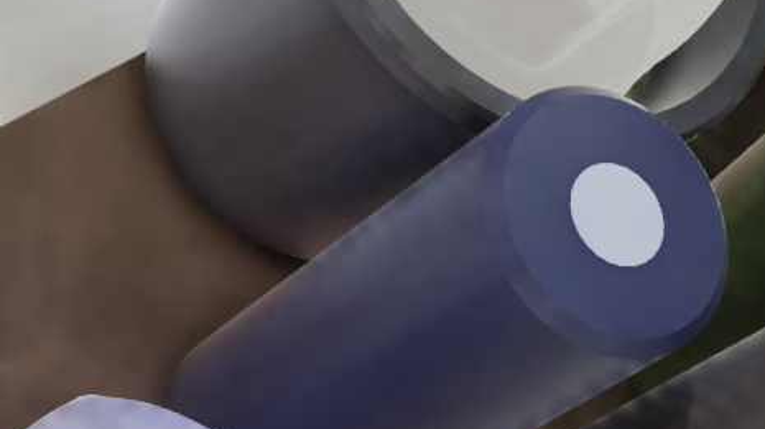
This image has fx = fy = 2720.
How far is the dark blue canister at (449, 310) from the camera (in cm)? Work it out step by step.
Physical size ≈ 7.2 cm
Edge pixels: (376, 212), (537, 427)
Apparent size = sqrt((537 - 376)^2 + (427 - 212)^2) = 269 px
Depth = focal length * physical size / apparent size = 2720 * 7.2 / 269 = 72.8 cm
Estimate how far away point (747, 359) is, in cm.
73.4
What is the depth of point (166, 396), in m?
0.821
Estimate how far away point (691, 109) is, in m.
0.770
